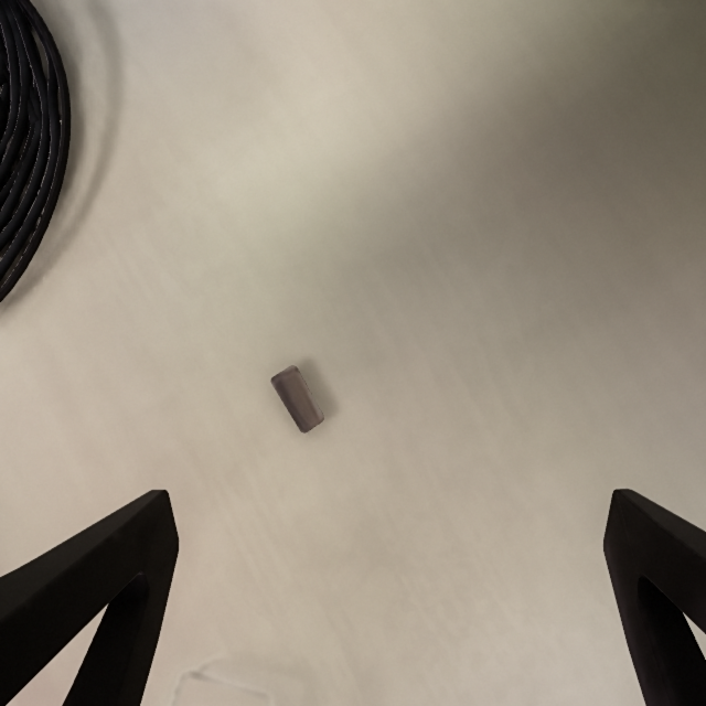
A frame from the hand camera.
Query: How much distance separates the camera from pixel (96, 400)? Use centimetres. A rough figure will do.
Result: 19cm.
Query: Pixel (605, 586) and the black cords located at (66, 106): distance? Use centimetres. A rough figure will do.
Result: 22cm.
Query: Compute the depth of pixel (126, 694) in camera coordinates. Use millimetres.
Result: 94mm.
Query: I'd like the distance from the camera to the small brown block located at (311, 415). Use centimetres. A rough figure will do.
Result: 19cm.
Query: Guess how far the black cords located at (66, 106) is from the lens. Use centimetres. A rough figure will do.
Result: 20cm.
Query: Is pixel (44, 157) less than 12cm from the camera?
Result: Nope.
